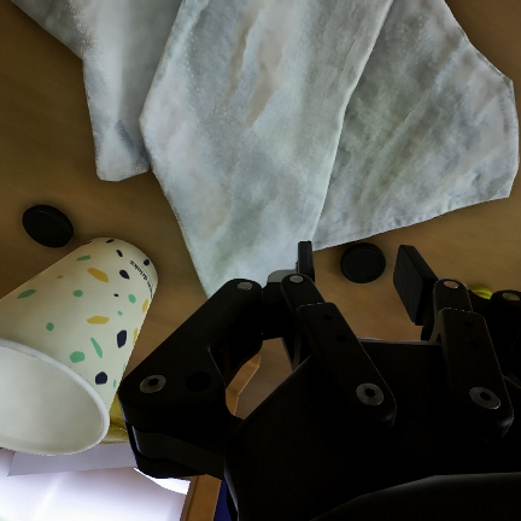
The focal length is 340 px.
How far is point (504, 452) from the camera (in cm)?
6.9
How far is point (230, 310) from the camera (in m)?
0.105
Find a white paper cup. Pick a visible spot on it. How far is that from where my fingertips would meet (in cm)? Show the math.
Where the fingertips would meet: pixel (353, 258), depth ≈ 17.1 cm
White paper cup: pixel (86, 314), depth ≈ 17.6 cm
Ahead = object depth − fingertip depth = 17.6 − 17.1 = 0.5 cm
Right of the fingertips ≈ -13.7 cm
Down from the fingertips ≈ 2.9 cm
Distance = √(ahead² + right² + down²) = √(0.5² + (-13.7)² + 2.9²) = 14.0 cm
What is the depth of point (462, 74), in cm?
15.9
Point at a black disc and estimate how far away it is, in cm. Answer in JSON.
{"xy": [57, 235], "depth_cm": 23.6}
